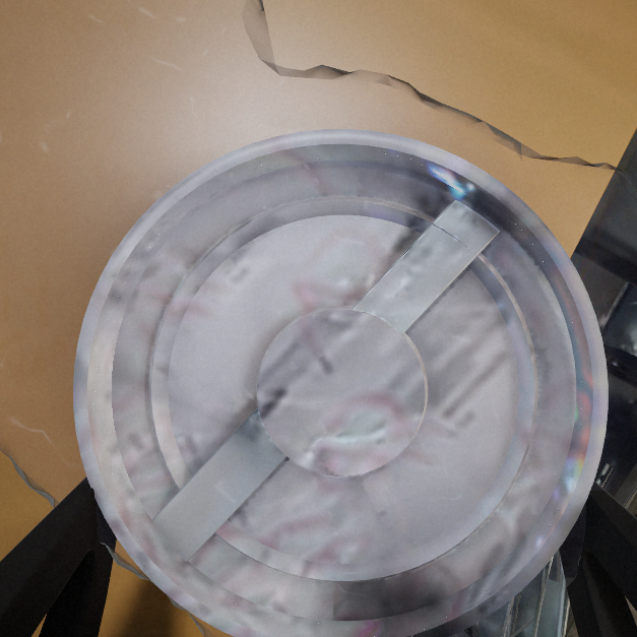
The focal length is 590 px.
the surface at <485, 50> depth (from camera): 16.7 centimeters
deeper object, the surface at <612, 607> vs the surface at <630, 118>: the surface at <630, 118>
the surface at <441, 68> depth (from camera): 16.7 centimeters
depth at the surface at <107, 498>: 11.2 centimeters
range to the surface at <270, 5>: 16.7 centimeters
